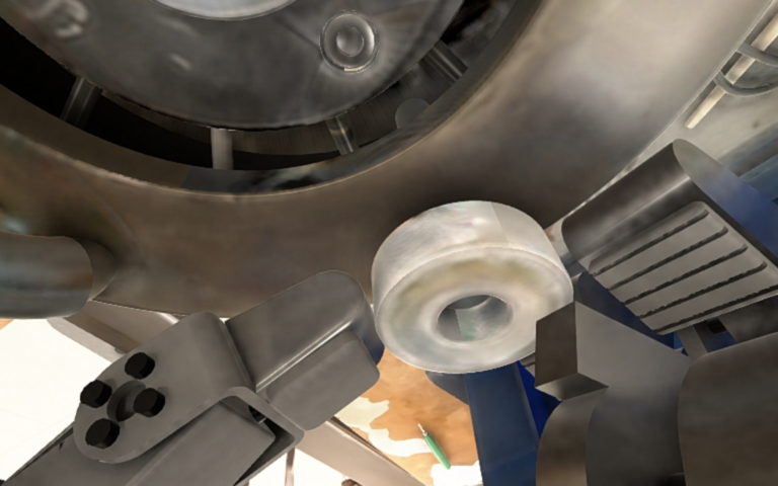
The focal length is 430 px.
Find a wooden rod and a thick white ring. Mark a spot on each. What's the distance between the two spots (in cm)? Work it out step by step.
Wooden rod: at (690, 124), depth ≈ 16.8 cm
Thick white ring: at (421, 247), depth ≈ 7.2 cm
Offset in the image plane ≈ 12.3 cm
Depth offset = 16.8 - 7.2 = 9.6 cm
Distance = sqrt(offset in the image plane^2 + depth offset^2) = sqrt(12.3^2 + 9.6^2) = 15.6 cm
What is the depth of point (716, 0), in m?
0.07
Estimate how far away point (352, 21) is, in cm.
8.5
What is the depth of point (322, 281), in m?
0.08
